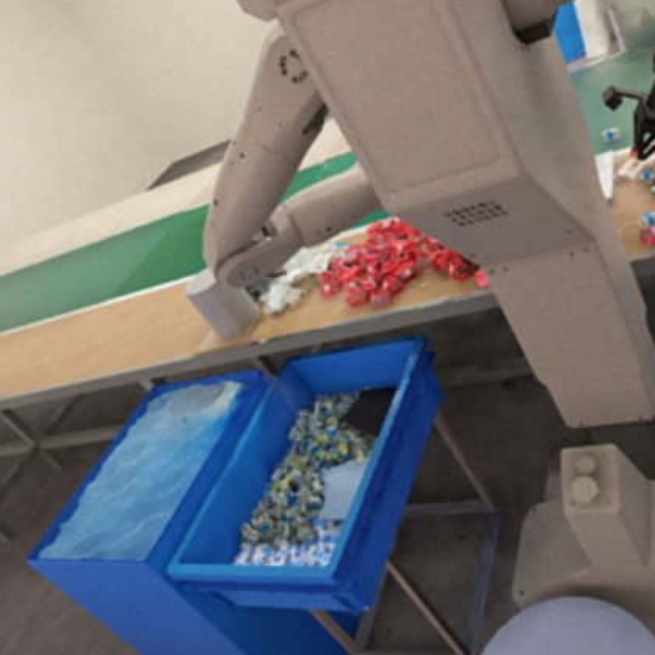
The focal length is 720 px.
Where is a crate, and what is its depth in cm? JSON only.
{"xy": [332, 563], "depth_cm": 122.9}
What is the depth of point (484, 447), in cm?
217.6
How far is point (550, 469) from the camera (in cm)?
167.2
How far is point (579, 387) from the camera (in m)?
1.242
